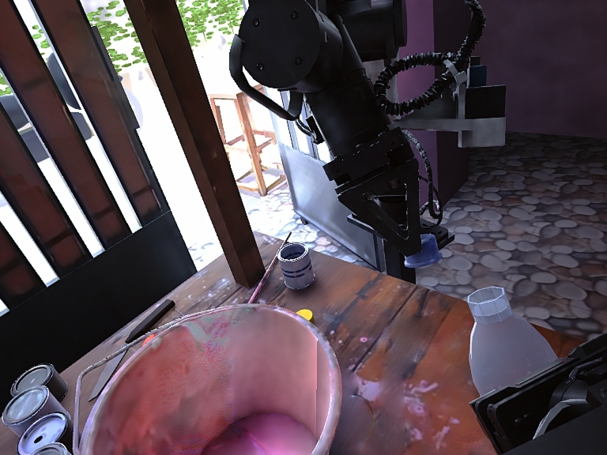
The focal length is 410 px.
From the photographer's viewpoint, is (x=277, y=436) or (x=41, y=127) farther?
(x=41, y=127)

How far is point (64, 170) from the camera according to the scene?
1294mm

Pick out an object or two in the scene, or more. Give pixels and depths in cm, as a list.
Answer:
- paint bucket (239, 378): 50.9 cm
- knife (149, 320): 71.3 cm

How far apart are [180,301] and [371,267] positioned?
1.20 meters

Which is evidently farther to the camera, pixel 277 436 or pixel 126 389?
pixel 277 436

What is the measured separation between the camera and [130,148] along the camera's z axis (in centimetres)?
144.7

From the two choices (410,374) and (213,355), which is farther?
(410,374)

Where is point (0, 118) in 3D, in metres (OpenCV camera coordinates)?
(-0.843, -0.302, 1.140)

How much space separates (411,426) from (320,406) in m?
0.12

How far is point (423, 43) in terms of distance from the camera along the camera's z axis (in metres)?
1.69

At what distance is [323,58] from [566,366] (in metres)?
0.24

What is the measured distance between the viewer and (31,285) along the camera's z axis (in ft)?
4.23

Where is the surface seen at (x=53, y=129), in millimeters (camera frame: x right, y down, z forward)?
(-761, -299, 1247)

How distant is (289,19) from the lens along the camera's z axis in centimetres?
25.3

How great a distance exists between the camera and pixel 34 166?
122.8cm

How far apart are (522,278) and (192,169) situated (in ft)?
4.71

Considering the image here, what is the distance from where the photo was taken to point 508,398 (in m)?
0.24

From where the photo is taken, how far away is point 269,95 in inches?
74.05
